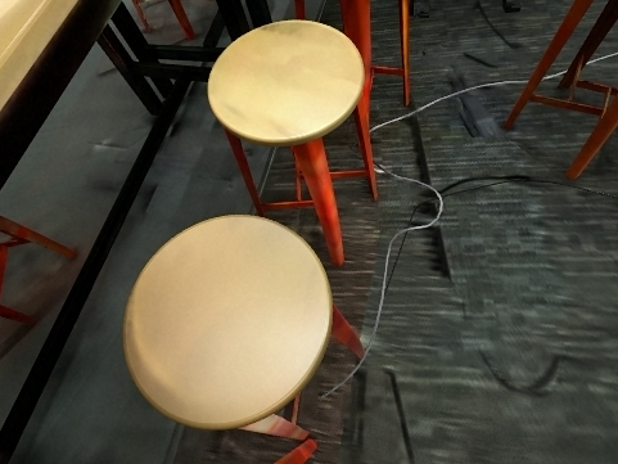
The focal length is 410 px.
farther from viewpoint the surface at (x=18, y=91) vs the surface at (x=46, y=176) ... The surface at (x=46, y=176)
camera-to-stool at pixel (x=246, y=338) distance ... 0.63 m
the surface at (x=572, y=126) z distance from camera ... 1.43 m
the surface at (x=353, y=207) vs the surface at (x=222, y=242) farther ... The surface at (x=353, y=207)
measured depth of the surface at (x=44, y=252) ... 1.53 m
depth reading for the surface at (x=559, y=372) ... 1.13 m
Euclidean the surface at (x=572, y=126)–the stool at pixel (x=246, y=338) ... 1.41 m
